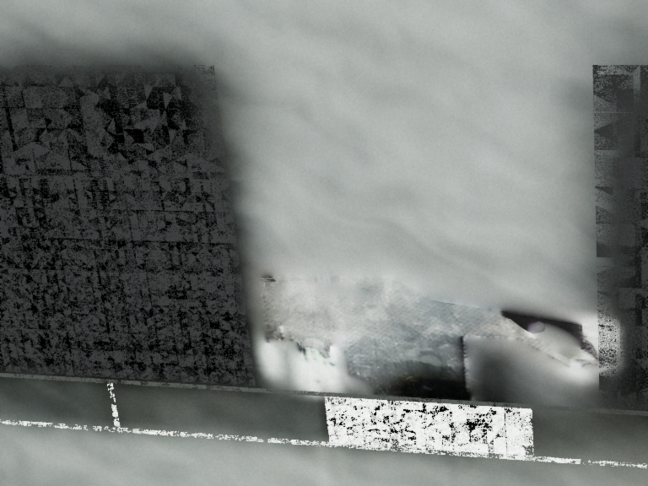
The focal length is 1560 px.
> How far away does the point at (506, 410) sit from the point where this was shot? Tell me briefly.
The camera is 13.7 ft from the point at (506, 410).
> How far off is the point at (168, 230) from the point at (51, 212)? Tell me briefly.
The distance is about 1.1 ft.
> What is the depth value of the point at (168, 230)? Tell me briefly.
I'd estimate 13.8 ft.
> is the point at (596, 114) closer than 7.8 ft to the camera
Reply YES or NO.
NO
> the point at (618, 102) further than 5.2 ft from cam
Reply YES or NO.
YES
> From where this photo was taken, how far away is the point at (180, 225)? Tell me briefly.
Around 13.8 ft.
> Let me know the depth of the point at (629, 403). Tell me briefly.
13.4 ft or so.
